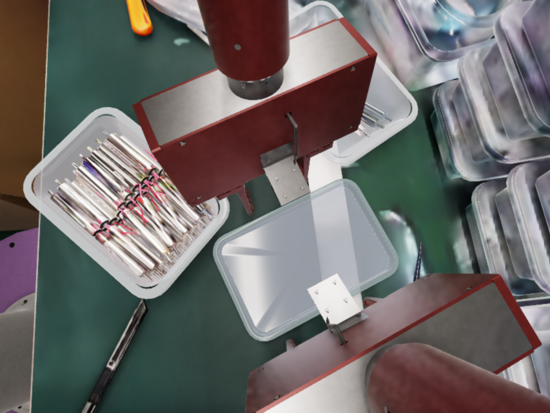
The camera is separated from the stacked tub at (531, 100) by twenty-five centimetres.
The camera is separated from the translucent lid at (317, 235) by thirty-eight centimetres.
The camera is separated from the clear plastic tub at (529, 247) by twenty-eight centimetres.
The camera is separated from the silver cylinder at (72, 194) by thirty-four centimetres.
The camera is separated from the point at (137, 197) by thirty-six centimetres.
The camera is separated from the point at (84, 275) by thirty-seven centimetres.
